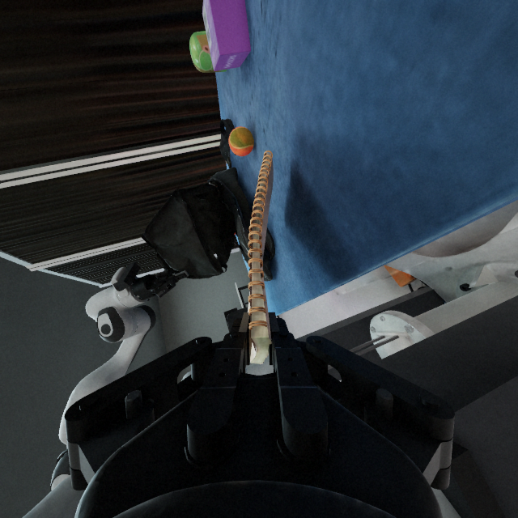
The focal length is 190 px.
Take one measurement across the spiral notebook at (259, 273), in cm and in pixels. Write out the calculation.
True size ≈ 19.1 cm
Edge pixels: (259, 364), (261, 166)
Size in the image = √((261 - 259)² + (364 - 166)²) = 198 px
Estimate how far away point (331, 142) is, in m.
0.161
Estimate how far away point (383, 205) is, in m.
0.132
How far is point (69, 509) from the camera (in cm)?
18.1
